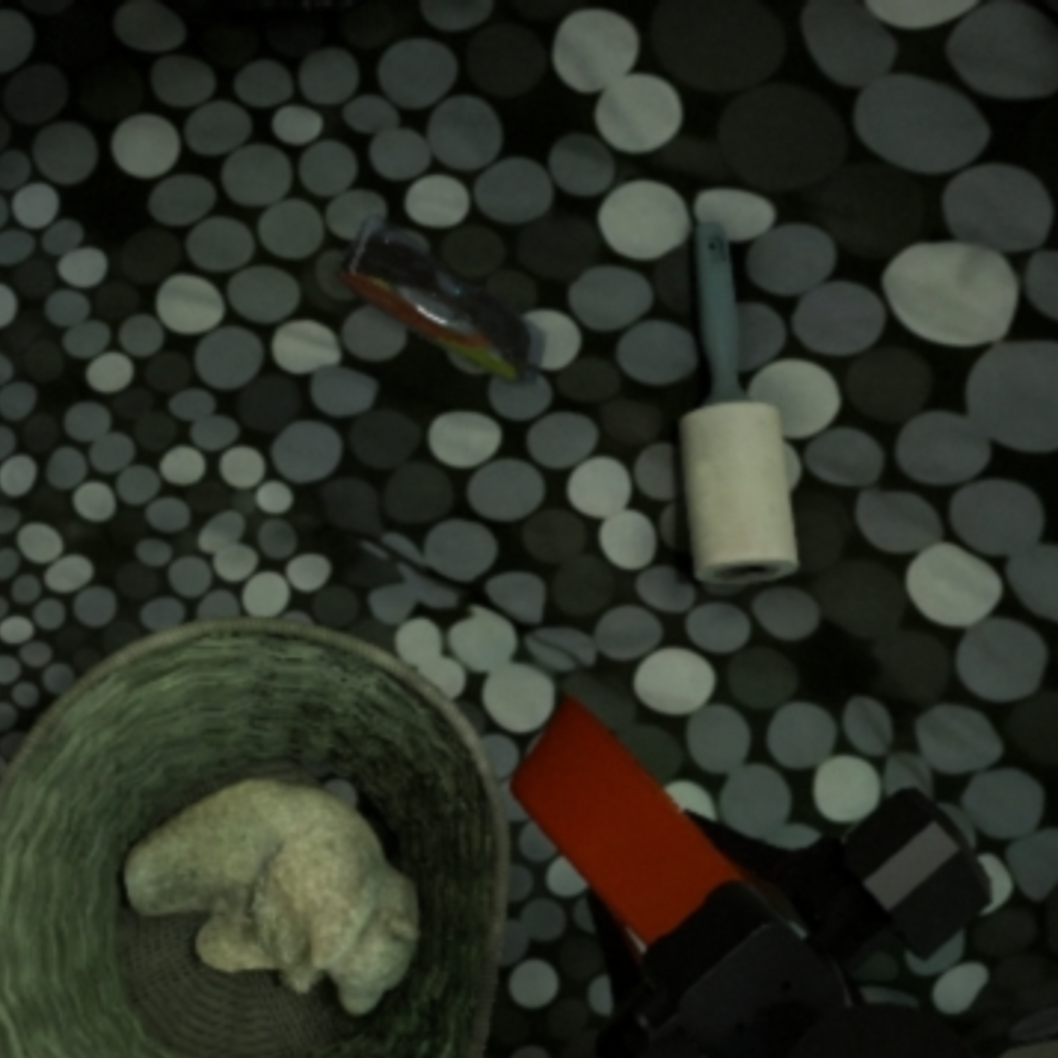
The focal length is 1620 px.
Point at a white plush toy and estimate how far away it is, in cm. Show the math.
Location: (303, 905)
Opposite edges: (145, 836), (420, 932)
Apparent size = √((420 − 145)² + (932 − 836)²) = 291 px
Physical size ≈ 17.5 cm
Depth = focal length × physical size / apparent size = 1620 × 17.5 / 291 = 97.4 cm
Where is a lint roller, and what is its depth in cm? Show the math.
Location: (754, 457)
Opposite edges: (706, 222), (748, 583)
Apparent size = √((748 − 706)² + (583 − 222)²) = 363 px
Physical size ≈ 23.7 cm
Depth = focal length × physical size / apparent size = 1620 × 23.7 / 363 = 105.8 cm
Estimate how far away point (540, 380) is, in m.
1.06
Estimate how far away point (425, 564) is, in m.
1.03
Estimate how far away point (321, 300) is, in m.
1.07
